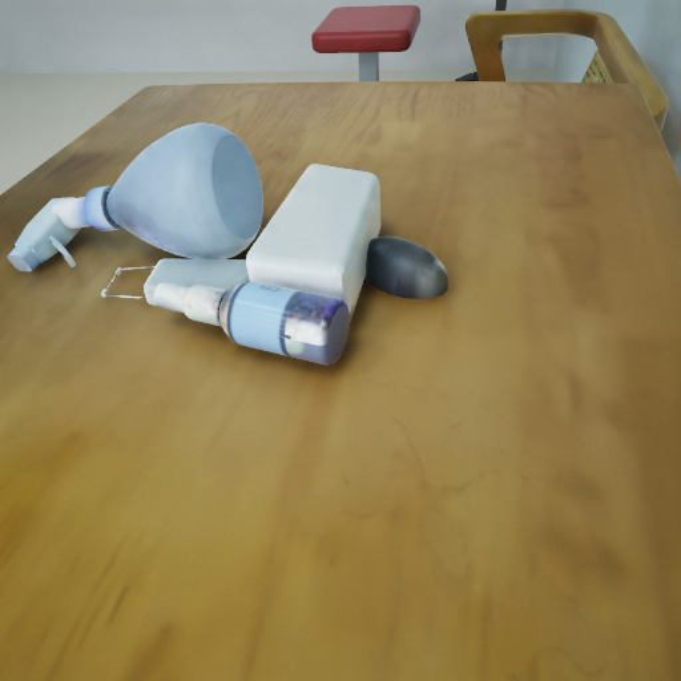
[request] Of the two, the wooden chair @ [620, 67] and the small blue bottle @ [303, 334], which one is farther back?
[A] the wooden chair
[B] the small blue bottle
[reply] [A] the wooden chair
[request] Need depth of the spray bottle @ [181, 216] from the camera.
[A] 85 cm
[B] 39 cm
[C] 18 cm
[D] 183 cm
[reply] [B] 39 cm
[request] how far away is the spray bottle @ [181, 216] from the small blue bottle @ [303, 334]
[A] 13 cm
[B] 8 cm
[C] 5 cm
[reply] [A] 13 cm
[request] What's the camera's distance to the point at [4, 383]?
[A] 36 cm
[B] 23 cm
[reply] [A] 36 cm
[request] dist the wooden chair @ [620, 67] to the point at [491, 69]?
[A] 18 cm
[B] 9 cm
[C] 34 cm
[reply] [C] 34 cm
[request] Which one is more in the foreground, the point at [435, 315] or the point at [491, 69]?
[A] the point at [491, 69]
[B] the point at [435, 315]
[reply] [B] the point at [435, 315]
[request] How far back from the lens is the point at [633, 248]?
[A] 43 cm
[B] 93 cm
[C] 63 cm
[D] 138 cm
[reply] [A] 43 cm
